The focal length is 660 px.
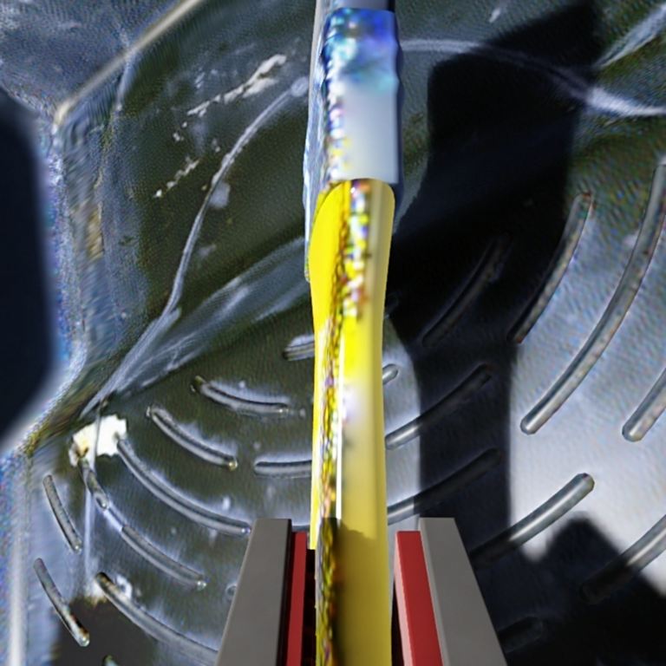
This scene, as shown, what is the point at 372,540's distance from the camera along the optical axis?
0.090 m

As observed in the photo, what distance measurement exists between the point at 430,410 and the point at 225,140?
0.415 ft

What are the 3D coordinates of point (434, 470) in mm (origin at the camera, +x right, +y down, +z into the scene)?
(19, 26, 125)

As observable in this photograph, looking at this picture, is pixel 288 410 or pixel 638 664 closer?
pixel 638 664

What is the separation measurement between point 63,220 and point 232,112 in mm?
82

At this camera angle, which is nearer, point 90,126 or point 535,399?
point 535,399

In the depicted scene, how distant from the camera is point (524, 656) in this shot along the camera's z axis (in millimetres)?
108

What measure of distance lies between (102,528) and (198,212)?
10.0 centimetres

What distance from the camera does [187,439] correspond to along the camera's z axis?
0.161m

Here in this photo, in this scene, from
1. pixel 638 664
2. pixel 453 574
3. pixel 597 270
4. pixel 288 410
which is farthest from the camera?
pixel 288 410

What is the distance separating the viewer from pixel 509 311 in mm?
126

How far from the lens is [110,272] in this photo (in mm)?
229

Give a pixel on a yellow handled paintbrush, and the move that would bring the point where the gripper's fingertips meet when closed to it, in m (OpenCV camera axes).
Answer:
[360,197], offset (0.001, -0.054, 0.003)

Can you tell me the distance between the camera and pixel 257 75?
0.212 meters

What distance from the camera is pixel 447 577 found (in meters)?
0.075

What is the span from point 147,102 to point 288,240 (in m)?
0.092

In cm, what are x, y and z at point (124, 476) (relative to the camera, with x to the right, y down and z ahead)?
(-5.4, 3.7, 17.0)

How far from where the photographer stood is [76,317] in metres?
0.232
